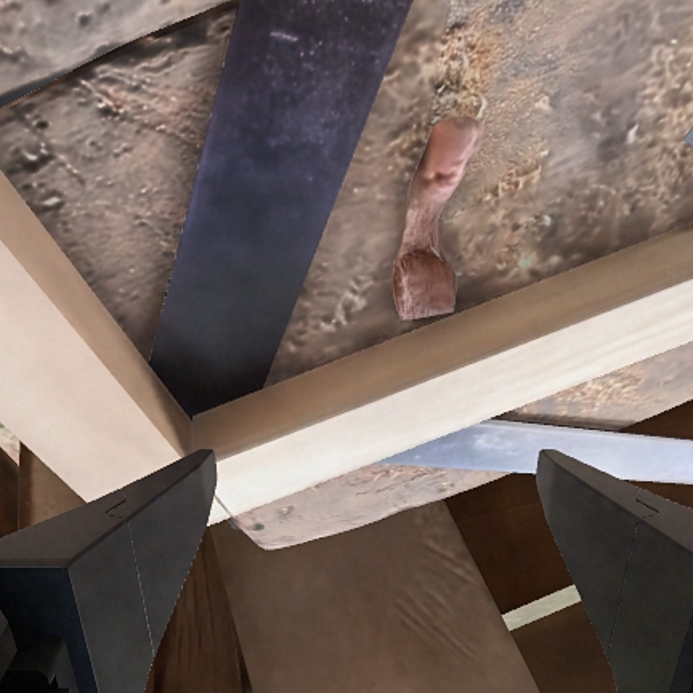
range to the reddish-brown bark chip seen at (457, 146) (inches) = 9
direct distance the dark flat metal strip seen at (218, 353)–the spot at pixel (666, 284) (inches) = 7
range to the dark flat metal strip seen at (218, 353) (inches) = 11
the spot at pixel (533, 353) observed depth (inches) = 11
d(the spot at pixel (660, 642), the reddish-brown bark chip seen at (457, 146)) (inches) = 6
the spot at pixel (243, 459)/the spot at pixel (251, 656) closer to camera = spot at pixel (243, 459)
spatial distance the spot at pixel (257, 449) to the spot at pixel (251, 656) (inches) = 35
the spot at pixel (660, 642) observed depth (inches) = 5
